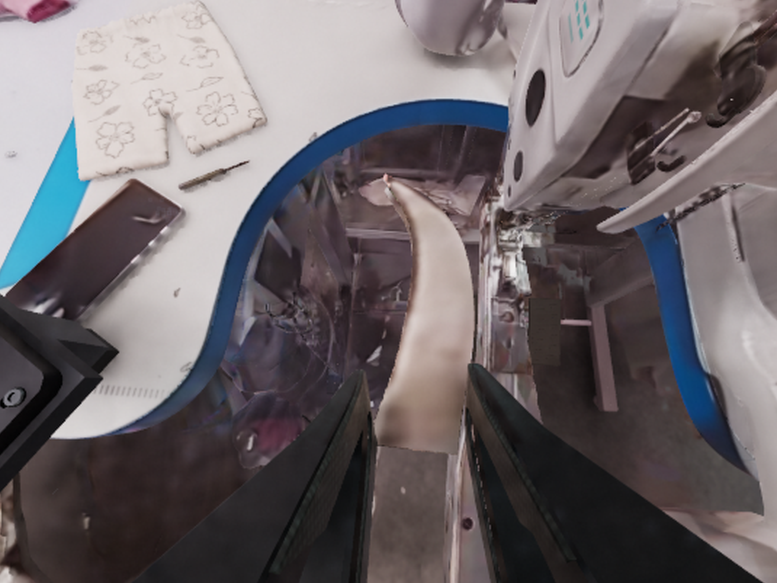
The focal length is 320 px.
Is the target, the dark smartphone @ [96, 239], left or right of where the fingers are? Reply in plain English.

To line up with the dark smartphone @ [96, 239], the gripper must shift left.

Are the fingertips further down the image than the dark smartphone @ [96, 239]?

Yes.

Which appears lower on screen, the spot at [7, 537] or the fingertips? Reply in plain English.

The spot at [7, 537] is lower in the photo.

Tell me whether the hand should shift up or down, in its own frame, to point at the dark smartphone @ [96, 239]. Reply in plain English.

In the end effector's frame, pointing straight at the dark smartphone @ [96, 239] requires the gripper to move down.

